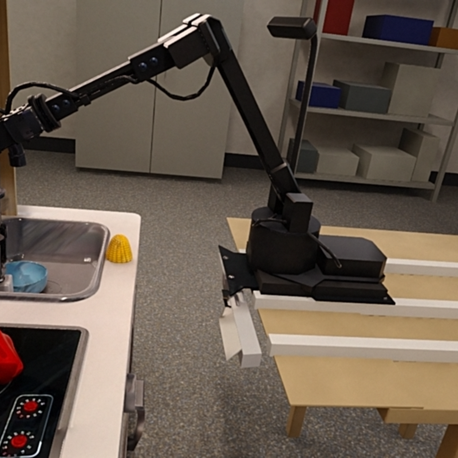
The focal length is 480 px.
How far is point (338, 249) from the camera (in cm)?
71.1
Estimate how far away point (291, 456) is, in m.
1.124
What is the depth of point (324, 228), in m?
0.987
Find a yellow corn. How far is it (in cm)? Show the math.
Pixel: (115, 251)
Endpoints: (119, 234), (119, 263)
Apparent size = 263 - 234 = 29 px
Real size ≈ 4.5 cm
Distance = focal length · real size / apparent size = 480 · 4.5 / 29 = 74.5 cm
